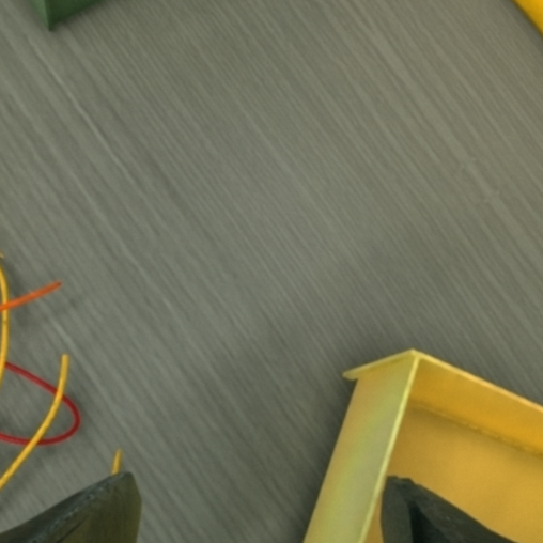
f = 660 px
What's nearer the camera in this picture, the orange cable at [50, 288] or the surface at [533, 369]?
The orange cable at [50, 288] sits closer.
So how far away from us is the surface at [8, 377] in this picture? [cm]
About 22.7 centimeters.
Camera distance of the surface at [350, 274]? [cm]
About 26.0 centimeters.
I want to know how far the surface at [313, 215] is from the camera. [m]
0.264 meters.
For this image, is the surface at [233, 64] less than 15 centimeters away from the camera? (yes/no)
no
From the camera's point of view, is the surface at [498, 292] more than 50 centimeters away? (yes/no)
no
